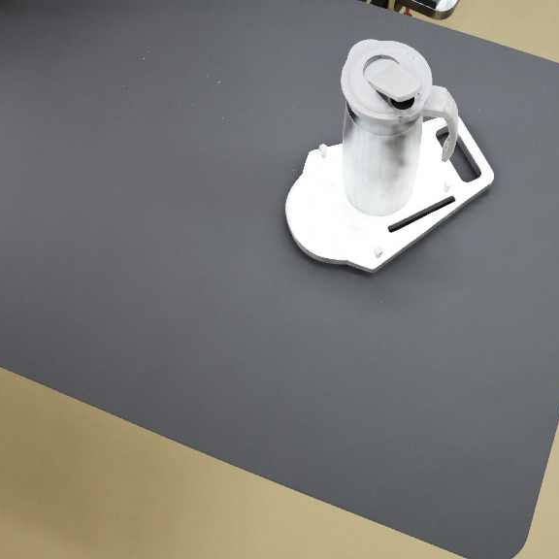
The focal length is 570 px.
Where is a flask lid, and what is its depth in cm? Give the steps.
Location: (387, 81)
Edges: (340, 82), (431, 82)
Size in the image = 431 - 340 = 91 px
True size ~ 8.7 cm
Distance from the camera = focal length * true size / size in the image = 570 * 8.7 / 91 = 54.5 cm
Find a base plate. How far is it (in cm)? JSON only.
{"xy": [328, 213], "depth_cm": 76.2}
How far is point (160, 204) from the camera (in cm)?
79.0
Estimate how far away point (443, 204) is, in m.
0.787
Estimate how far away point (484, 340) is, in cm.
73.6
